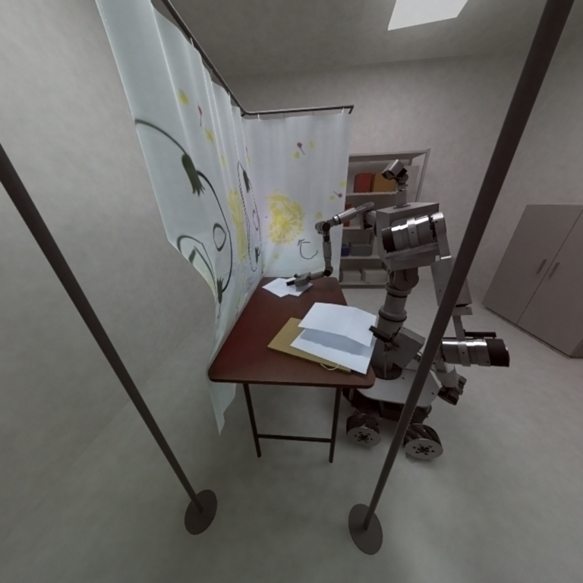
3D dist the spot at pixel 115,334 to the brown paper file folder at 293,327: 1.281 m
spatial distance the spot at pixel 159,442 to the spot at pixel 374,440: 1.036 m
farther target (the spot at pixel 237,462, the brown paper file folder at 293,327): The spot at pixel 237,462
